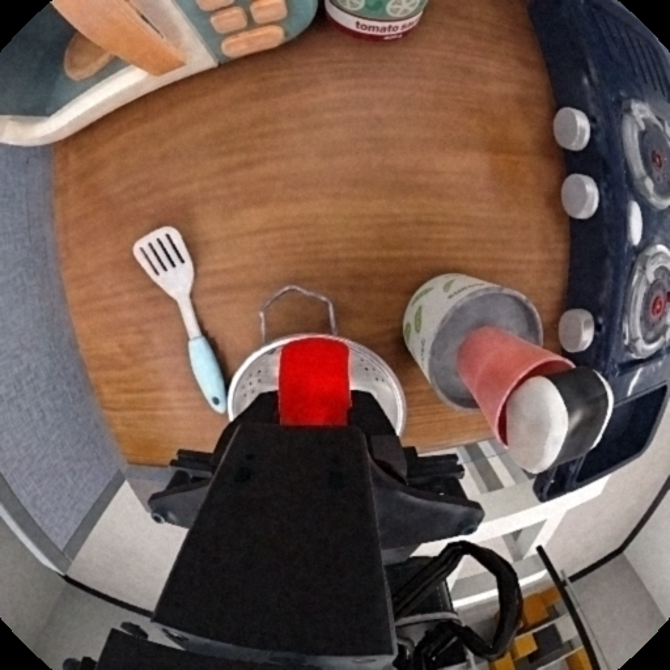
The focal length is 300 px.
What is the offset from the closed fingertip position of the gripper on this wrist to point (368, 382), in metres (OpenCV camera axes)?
(0.028, -0.007, 0.044)

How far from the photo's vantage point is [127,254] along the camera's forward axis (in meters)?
0.164

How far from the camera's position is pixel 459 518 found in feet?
0.226

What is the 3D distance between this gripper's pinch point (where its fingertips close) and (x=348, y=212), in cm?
11.0

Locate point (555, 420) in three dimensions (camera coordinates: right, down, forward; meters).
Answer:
(0.061, 0.024, 0.066)

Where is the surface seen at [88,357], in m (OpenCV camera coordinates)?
(-0.200, 0.019, 0.188)

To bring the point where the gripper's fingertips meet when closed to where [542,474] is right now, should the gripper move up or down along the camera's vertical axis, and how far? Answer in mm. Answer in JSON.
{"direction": "down", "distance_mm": 76}

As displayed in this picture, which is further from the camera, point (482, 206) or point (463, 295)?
point (482, 206)

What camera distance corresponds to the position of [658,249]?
0.117m

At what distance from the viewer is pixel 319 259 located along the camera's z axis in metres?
0.170

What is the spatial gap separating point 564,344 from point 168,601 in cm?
23.1

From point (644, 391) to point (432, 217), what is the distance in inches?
9.11

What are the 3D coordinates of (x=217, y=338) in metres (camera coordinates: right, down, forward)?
(-0.075, 0.002, 0.184)

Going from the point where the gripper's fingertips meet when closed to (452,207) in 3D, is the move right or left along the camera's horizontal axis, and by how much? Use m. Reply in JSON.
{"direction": "right", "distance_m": 0.077}

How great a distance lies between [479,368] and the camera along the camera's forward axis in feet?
0.372

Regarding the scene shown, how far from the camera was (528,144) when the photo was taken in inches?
5.65

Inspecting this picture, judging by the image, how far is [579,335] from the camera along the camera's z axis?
15.0 cm

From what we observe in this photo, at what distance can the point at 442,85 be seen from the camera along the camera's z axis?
13.3 cm

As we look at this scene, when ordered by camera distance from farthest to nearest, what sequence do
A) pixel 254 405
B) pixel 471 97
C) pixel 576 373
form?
pixel 471 97 > pixel 254 405 > pixel 576 373

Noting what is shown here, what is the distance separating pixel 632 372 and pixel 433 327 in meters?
0.184

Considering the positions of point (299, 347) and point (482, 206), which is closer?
point (299, 347)

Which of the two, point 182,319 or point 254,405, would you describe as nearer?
point 254,405

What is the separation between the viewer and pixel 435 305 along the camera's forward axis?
140 millimetres

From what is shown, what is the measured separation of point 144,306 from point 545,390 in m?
0.219

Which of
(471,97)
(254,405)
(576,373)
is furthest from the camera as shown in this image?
(471,97)

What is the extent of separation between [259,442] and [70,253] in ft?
0.753

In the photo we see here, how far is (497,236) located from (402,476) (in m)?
0.159
